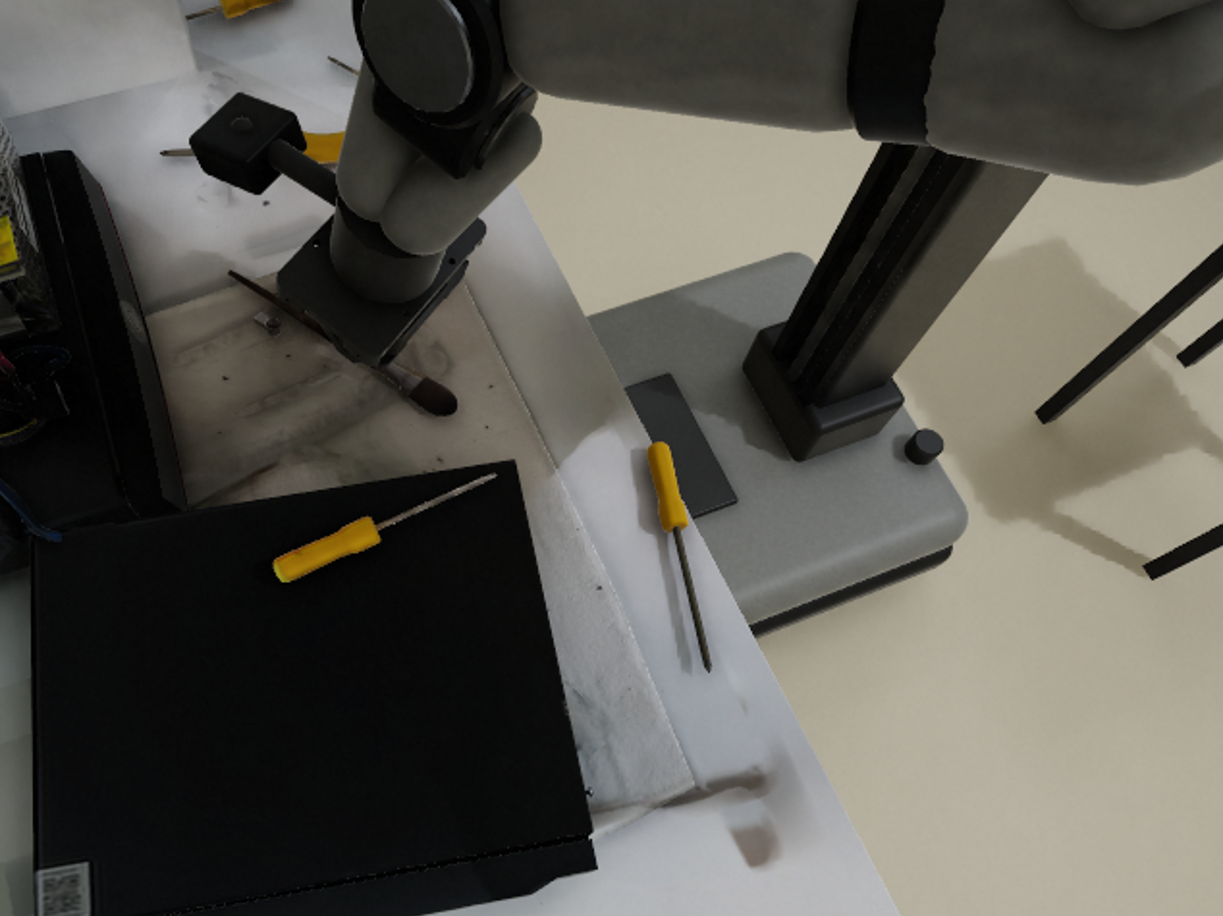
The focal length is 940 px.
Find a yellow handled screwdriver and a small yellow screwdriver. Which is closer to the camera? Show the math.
Yellow handled screwdriver: pixel (660, 473), depth ≈ 56.0 cm
Small yellow screwdriver: pixel (336, 548), depth ≈ 48.2 cm
Depths: 48.2 < 56.0
Closer: small yellow screwdriver
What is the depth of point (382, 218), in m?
0.429
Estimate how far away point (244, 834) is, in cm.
44.4
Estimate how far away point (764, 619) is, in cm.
121.4
